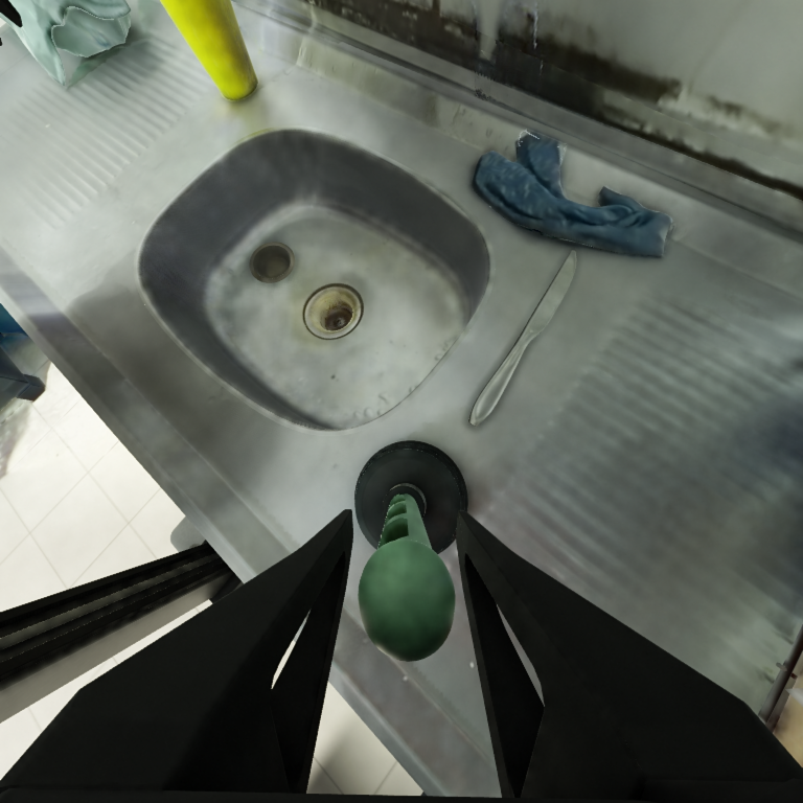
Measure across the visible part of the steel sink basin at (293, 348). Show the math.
Actual span ≈ 40.4 cm
Opposite edges: (194, 175), (437, 370)
Apparent span = √((437 - 194)² + (370 - 175)²) = 312 px
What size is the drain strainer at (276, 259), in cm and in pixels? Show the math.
Actual span ≈ 6.9 cm
Opposite edges: (251, 272), (292, 252)
Apparent span = √((292 - 251)² + (272 - 252)²) = 46 px
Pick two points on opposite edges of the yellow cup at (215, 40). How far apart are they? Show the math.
Actual span ≈ 6.4 cm
Opposite edges: (194, 54), (239, 25)
Apparent span = √((239 - 194)² + (54 - 25)²) = 54 px
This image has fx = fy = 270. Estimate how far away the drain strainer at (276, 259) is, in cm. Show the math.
Depth = focal length × actual span / apparent span = 270 × 6.9 / 46 = 40.5 cm
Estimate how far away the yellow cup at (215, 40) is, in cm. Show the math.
Depth = focal length × actual span / apparent span = 270 × 6.4 / 54 = 32.0 cm
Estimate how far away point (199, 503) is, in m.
0.230
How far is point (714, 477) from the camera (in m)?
0.212
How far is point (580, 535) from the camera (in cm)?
21.2
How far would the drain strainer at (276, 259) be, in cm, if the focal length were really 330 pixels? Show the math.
Depth = focal length × actual span / apparent span = 330 × 6.9 / 46 = 49.5 cm
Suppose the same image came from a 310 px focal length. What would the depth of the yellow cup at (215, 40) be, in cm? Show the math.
Depth = focal length × actual span / apparent span = 310 × 6.4 / 54 = 36.7 cm
